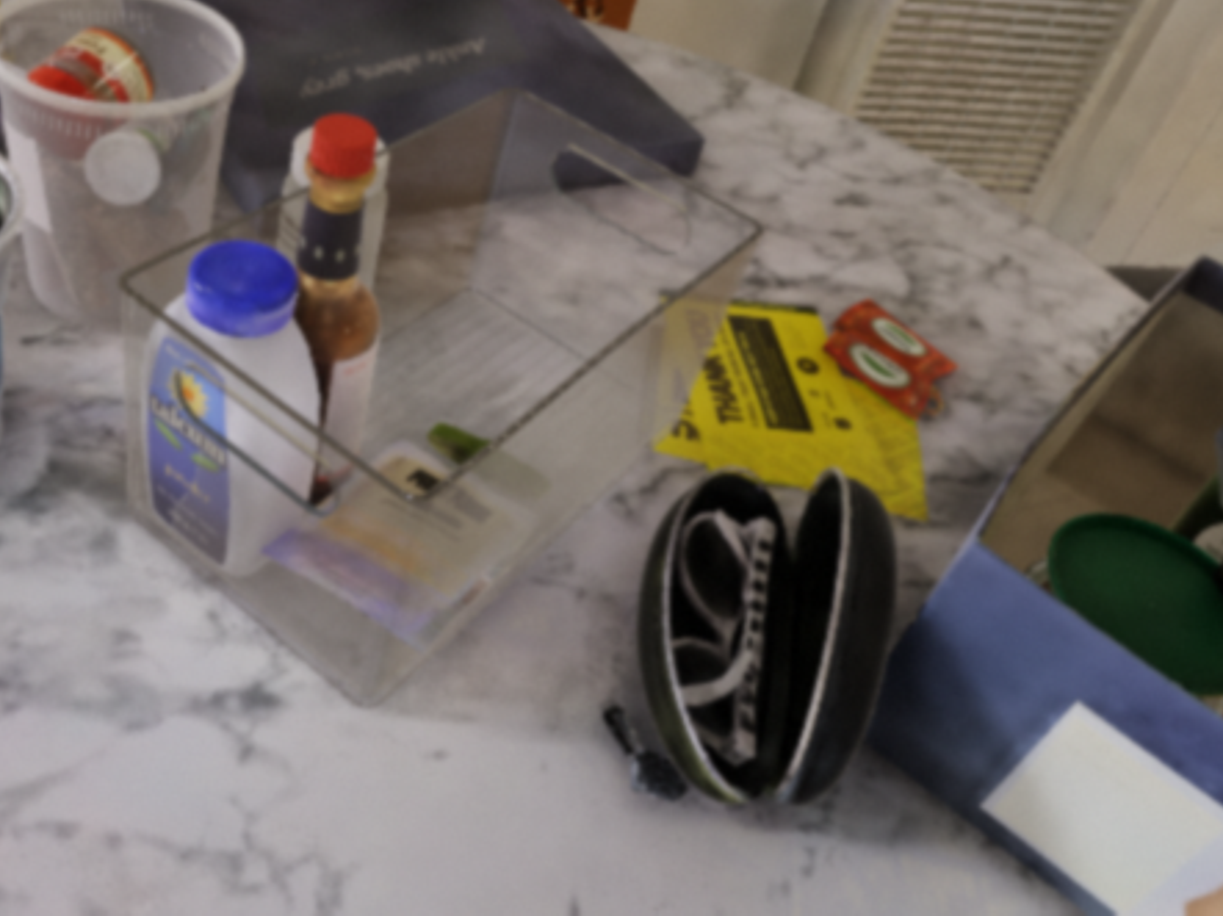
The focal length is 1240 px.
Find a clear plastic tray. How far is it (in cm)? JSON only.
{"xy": [452, 275], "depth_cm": 67.3}
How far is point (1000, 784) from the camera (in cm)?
47.9
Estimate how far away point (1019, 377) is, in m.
0.737
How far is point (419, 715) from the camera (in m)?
0.491
